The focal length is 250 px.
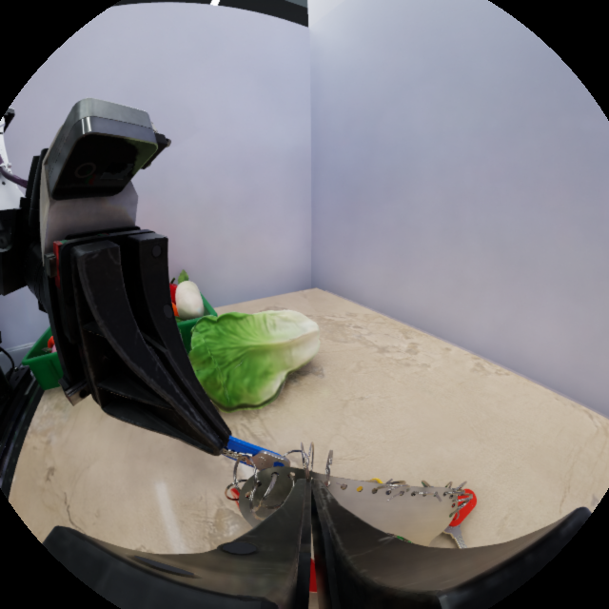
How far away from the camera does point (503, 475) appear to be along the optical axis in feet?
0.46

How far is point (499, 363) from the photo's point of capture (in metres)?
0.32

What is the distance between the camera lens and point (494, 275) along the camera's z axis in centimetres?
31.2

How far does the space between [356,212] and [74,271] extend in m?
0.57

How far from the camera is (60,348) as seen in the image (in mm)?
81

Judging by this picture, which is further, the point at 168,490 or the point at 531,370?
the point at 531,370

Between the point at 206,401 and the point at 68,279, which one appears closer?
the point at 68,279

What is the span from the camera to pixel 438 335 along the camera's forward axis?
1.408 ft

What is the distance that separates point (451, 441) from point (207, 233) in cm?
63.1

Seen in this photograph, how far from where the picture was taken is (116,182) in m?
0.08

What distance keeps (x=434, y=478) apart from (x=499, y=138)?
1.530 feet

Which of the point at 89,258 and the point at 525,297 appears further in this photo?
the point at 525,297

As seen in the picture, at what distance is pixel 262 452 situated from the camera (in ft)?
0.36

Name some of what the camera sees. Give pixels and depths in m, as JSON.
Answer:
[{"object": "grey keyring", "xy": [424, 517], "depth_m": 0.102}, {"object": "white radish", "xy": [186, 299], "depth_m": 0.393}]

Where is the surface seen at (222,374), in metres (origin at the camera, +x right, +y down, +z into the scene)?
(-0.090, 0.076, 0.249)

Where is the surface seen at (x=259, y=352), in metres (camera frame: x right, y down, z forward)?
(-0.051, 0.054, 0.271)

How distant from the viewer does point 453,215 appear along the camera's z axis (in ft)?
1.16

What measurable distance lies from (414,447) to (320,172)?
67.8cm
